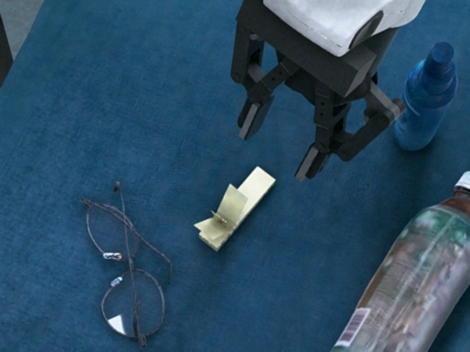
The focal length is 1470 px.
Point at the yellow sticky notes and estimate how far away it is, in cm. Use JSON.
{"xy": [216, 233], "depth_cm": 113.7}
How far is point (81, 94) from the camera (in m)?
1.22
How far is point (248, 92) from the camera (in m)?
1.08
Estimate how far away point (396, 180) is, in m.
1.20
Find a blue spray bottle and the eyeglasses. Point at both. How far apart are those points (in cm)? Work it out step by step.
Blue spray bottle: at (435, 97), depth ≈ 111.7 cm
Eyeglasses: at (125, 316), depth ≈ 115.3 cm
Difference across the image ≈ 29.4 cm
Depth difference = 115.3 − 111.7 = 3.6 cm
Distance = √(difference across the image² + depth difference²) = √(29.4² + 3.6²) = 29.6 cm
